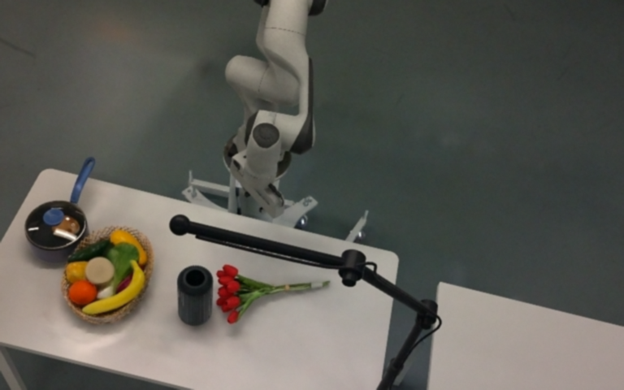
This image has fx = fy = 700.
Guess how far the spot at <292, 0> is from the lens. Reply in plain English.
Roughly 1.80m from the viewpoint.
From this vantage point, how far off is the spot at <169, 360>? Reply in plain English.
About 1.96m.
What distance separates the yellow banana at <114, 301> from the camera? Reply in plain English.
Around 1.96m.
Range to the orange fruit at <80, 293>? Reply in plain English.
Roughly 1.95m from the viewpoint.
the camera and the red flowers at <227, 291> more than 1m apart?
Yes.
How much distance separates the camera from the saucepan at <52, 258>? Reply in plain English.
2.05m from the camera.
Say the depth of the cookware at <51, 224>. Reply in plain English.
Approximately 2.01m.
